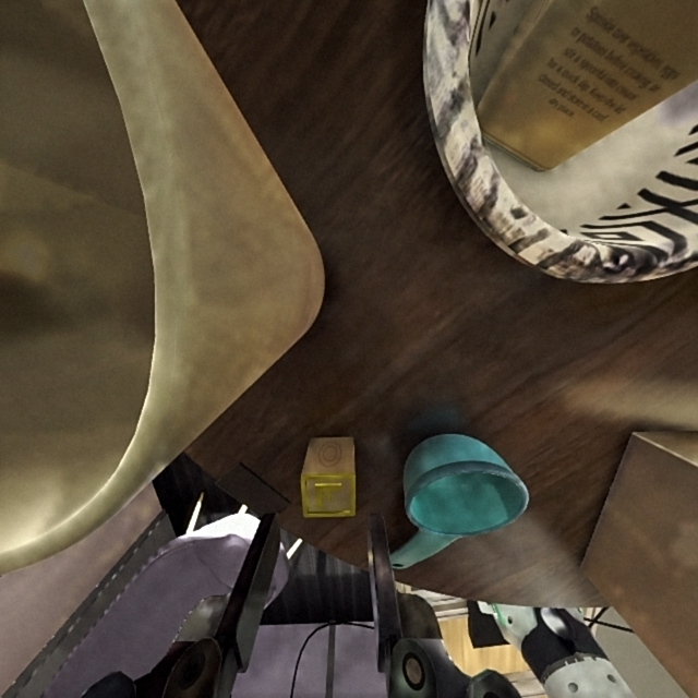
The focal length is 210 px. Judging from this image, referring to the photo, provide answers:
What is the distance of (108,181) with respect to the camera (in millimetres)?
65

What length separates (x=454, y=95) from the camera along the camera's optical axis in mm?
63

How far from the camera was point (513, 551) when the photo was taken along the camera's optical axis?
0.168 m

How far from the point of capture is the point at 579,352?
125 mm

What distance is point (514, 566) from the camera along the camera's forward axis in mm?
173

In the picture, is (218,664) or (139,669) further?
(139,669)

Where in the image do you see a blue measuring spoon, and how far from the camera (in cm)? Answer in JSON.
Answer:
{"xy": [486, 496], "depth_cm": 12.8}

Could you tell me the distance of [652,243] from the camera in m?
0.074

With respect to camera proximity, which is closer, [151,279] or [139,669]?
[151,279]

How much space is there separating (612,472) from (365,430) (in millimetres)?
182

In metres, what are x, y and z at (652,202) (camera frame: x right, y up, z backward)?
(0.133, 0.064, -0.090)

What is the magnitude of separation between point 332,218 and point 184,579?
1.922 metres

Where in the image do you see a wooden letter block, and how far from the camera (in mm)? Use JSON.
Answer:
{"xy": [332, 469], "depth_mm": 112}

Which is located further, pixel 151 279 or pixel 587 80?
pixel 151 279

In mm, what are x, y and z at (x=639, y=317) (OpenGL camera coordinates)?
(168, 18, -119)

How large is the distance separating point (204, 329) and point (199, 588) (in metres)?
1.990

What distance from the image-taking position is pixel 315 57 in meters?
0.089

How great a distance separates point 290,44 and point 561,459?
0.907 ft

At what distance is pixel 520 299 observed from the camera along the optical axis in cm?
11.6
